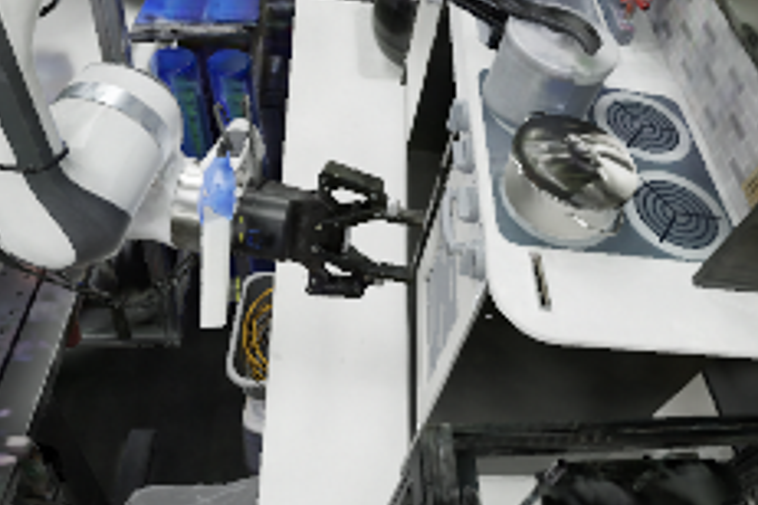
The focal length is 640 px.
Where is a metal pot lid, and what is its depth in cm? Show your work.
Location: (546, 152)
Endpoints: (515, 132), (632, 190)
Size in pixels = sqrt((632 - 515)^2 + (190 - 132)^2) = 131 px
True size: about 11.8 cm
Distance = focal length * true size / size in pixels = 640 * 11.8 / 131 = 57.6 cm
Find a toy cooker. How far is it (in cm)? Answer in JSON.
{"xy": [572, 40], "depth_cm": 64.1}
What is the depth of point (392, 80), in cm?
152.9
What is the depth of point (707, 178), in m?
0.701
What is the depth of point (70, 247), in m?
0.461
